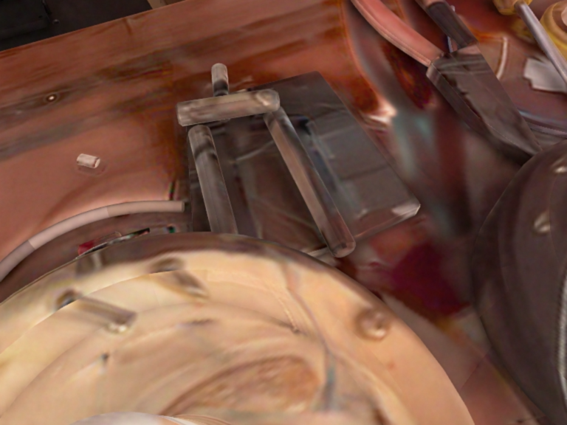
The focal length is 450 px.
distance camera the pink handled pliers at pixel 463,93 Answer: 25.4 centimetres
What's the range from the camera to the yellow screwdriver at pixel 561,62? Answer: 26.8 centimetres
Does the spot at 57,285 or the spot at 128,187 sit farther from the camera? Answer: the spot at 128,187
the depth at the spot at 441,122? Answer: 25.6 centimetres
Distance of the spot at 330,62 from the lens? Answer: 27.9 centimetres
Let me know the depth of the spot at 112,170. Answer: 23.1 centimetres
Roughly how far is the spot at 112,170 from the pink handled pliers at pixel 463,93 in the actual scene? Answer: 19.6 centimetres
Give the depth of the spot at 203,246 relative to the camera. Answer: 15.4 centimetres
